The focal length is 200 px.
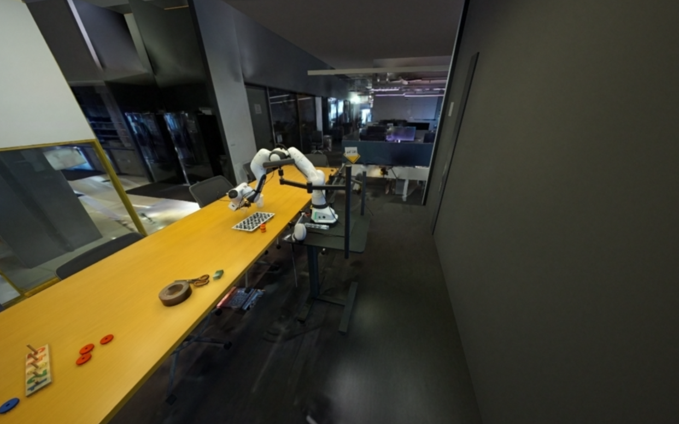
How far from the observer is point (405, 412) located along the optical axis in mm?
1377

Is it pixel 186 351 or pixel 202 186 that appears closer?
pixel 186 351

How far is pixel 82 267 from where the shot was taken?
1.240 metres

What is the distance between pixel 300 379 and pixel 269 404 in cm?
24.4

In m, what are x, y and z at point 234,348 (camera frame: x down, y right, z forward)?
(1.190, -0.904, 1.757)

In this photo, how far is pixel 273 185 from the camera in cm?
251.2

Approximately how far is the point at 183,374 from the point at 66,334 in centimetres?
104.8

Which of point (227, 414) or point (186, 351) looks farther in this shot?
point (186, 351)

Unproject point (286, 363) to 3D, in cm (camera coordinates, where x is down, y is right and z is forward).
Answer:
(124.5, -43.2, 164.9)

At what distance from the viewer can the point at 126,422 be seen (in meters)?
1.342

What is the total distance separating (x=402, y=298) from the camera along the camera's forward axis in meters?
2.222

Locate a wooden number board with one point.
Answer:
(40, 380)

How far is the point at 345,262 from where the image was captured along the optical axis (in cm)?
273.7

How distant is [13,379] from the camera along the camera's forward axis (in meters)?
0.718

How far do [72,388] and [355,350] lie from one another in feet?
5.224

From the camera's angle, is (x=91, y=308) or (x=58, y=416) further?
(x=91, y=308)

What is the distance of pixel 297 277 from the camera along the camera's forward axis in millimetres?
2498

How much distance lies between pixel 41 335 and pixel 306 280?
1.839 meters
